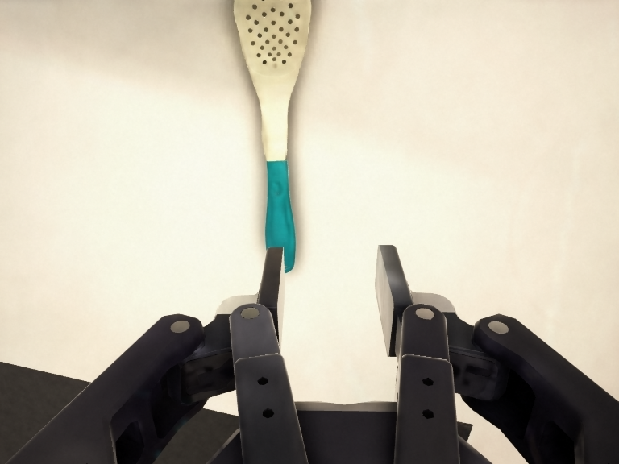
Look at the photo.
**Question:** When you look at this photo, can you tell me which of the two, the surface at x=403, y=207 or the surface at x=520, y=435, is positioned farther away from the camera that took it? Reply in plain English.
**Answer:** Of the surface at x=403, y=207 and the surface at x=520, y=435, the camera is farther from the surface at x=403, y=207.

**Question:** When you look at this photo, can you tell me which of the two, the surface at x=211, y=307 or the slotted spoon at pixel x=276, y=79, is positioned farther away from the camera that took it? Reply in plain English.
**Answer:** Of the surface at x=211, y=307 and the slotted spoon at pixel x=276, y=79, the camera is farther from the surface at x=211, y=307.

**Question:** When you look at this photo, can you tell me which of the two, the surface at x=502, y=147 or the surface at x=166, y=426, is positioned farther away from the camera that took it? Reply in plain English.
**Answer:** Of the surface at x=502, y=147 and the surface at x=166, y=426, the camera is farther from the surface at x=502, y=147.

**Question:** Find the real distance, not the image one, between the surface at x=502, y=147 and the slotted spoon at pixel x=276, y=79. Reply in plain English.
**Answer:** The estimated distance from the slotted spoon at pixel x=276, y=79 to the surface at x=502, y=147 is 134 mm.

